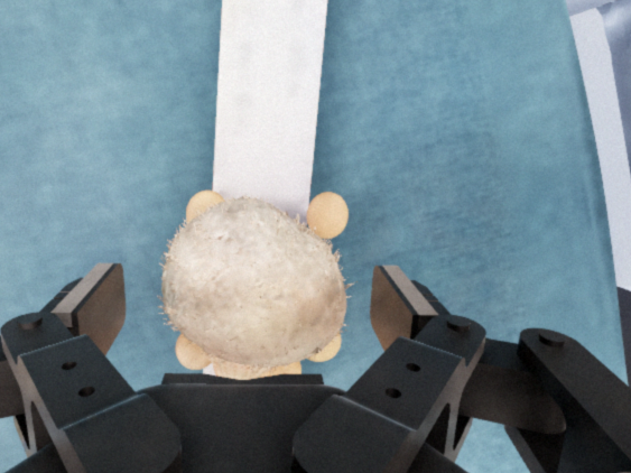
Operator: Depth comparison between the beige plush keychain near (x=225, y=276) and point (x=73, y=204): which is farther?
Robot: point (x=73, y=204)
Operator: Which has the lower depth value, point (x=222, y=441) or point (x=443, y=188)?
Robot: point (x=222, y=441)
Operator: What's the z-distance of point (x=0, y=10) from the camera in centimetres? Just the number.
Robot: 18.9
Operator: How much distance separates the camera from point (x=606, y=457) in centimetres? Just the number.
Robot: 7.9
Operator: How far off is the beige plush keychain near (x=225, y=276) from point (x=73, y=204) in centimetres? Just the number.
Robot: 12.3
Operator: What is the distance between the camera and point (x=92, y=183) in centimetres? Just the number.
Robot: 21.0
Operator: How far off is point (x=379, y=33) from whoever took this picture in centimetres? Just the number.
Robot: 21.8
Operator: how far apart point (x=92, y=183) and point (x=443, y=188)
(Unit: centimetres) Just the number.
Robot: 18.1
